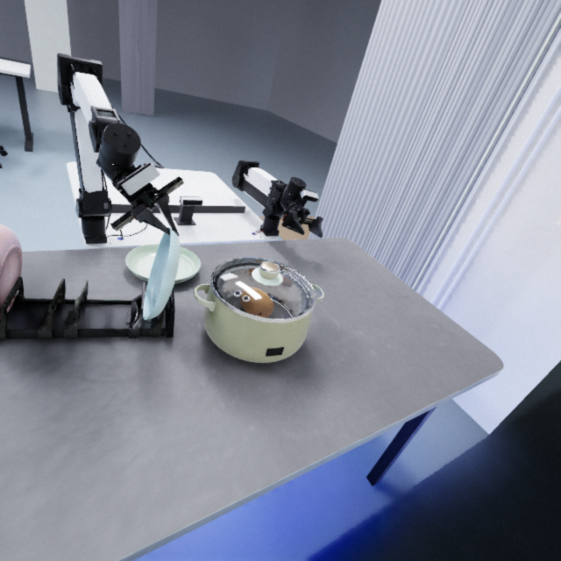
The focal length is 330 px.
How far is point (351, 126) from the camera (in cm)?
225.4
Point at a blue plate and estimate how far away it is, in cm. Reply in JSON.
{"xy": [163, 258], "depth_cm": 76.8}
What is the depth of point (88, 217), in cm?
92.1
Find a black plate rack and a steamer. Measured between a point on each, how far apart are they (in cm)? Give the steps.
Black plate rack: at (68, 316), depth ≈ 69.5 cm
Steamer: at (240, 338), depth ≈ 66.5 cm
Gap across the image ≈ 36.9 cm
Depth gap = 69.5 − 66.5 = 3.0 cm
Distance = √(gap across the image² + depth gap²) = √(36.9² + 3.0²) = 37.0 cm
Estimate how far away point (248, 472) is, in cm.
52.7
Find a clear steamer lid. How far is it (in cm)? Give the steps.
Position in the image: (254, 286)
Edges: (211, 278), (316, 299)
Size in the image = √((316 − 211)² + (299 − 278)²) = 107 px
True size ≈ 23.4 cm
Distance = focal length × true size ÷ size in the image = 330 × 23.4 ÷ 107 = 72.2 cm
